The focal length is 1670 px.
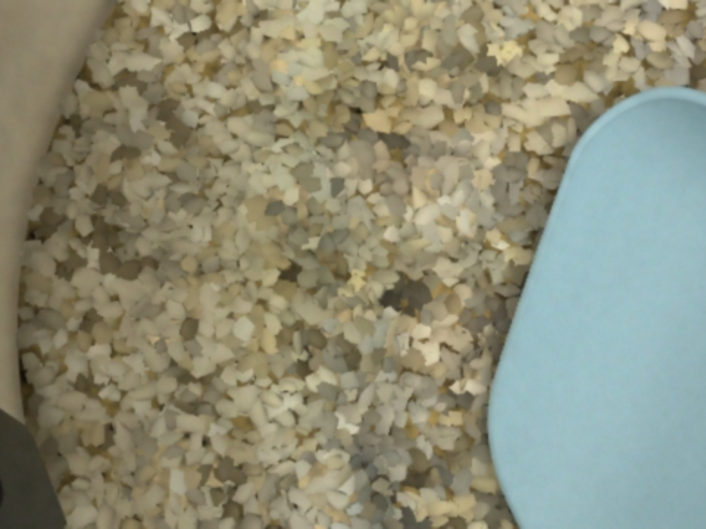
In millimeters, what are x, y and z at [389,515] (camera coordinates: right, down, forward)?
(5, 38, 254)

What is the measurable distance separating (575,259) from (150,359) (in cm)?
6.6

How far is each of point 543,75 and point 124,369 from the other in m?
0.08

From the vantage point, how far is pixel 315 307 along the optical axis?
0.25 metres

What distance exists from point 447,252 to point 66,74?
0.07 metres

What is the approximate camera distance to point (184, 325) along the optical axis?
0.801 ft

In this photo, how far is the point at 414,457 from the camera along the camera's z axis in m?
0.27

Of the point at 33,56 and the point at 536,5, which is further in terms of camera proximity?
the point at 536,5

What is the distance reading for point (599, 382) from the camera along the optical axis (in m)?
0.26

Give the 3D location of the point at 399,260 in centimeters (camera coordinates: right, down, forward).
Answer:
(0.7, -0.1, 26.3)

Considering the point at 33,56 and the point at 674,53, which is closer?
the point at 33,56

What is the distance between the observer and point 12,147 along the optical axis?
0.24m

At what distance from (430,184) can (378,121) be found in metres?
0.01

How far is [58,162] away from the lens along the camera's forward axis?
25.7 cm

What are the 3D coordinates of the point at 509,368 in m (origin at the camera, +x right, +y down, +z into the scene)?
(0.024, 0.016, 0.260)

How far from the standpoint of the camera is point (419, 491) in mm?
265

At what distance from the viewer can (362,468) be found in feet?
0.83

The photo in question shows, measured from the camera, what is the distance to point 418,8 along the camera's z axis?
10.19 inches

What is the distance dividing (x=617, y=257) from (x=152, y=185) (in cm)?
7.2
